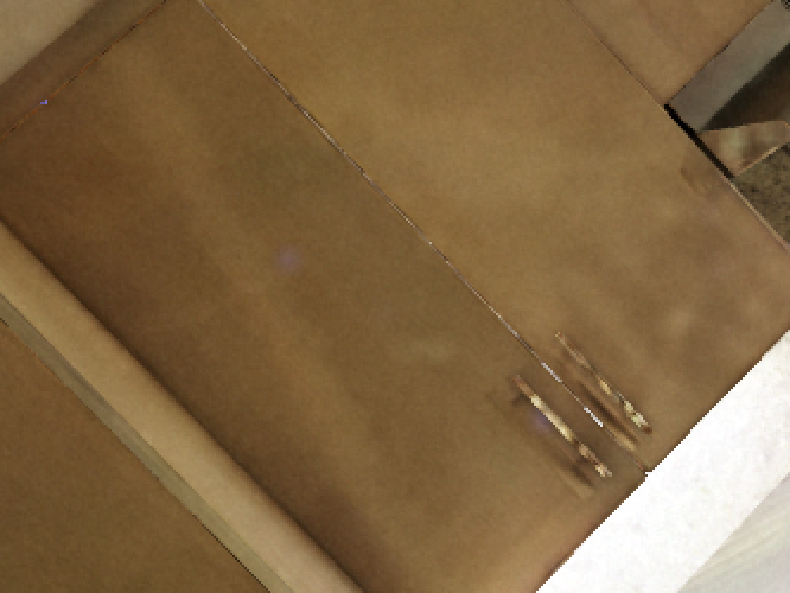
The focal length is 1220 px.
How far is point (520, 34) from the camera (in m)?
1.816
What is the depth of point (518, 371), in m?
1.777
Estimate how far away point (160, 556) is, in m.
1.321
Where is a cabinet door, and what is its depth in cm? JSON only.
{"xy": [240, 176], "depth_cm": 172.8}
